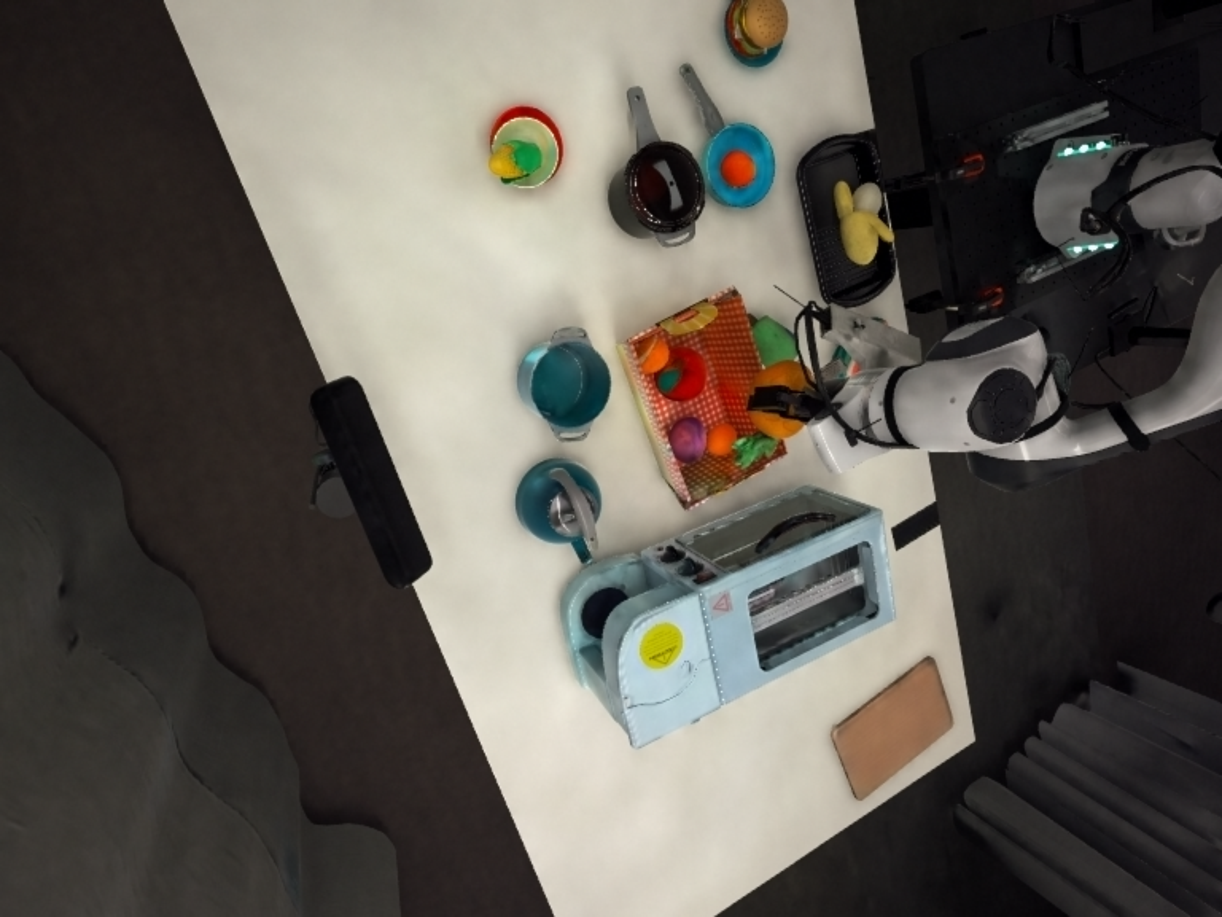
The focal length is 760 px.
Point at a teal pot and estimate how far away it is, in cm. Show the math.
Location: (572, 390)
Endpoints: (535, 347), (599, 414)
Apparent size = √((599 − 535)² + (414 − 347)²) = 93 px
Real size ≈ 12.3 cm
Distance from the camera = focal length × real size ÷ apparent size = 760 × 12.3 ÷ 93 = 100.5 cm
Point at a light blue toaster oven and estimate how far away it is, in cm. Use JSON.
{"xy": [630, 639], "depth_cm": 94.8}
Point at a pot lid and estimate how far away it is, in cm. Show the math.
Location: (659, 204)
Endpoints: (665, 142), (665, 230)
Apparent size = 230 − 142 = 88 px
Real size ≈ 11.0 cm
Distance from the camera = focal length × real size ÷ apparent size = 760 × 11.0 ÷ 88 = 95.0 cm
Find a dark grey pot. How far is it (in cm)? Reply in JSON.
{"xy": [618, 201], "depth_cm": 99.6}
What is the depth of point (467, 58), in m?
0.937
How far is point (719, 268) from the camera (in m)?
1.132
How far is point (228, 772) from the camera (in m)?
1.326
